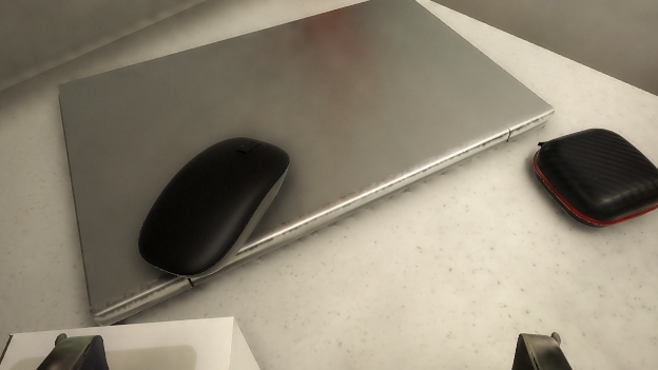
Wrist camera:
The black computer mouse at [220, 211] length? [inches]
4.1 in
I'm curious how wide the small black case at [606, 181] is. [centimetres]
7.3 cm
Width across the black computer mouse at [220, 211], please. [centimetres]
6.0 cm
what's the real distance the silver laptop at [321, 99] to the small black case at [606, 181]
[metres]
0.221 m
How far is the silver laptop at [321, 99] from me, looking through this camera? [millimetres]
368 mm
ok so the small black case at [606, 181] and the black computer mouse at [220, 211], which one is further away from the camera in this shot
The small black case
